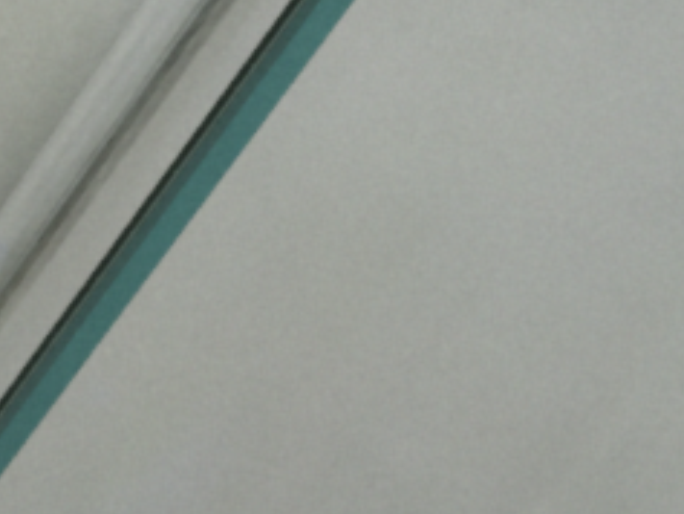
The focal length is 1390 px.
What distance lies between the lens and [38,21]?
1055 mm

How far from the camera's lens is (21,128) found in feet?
3.58

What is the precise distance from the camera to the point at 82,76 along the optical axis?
3.562ft

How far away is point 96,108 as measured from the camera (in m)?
1.10
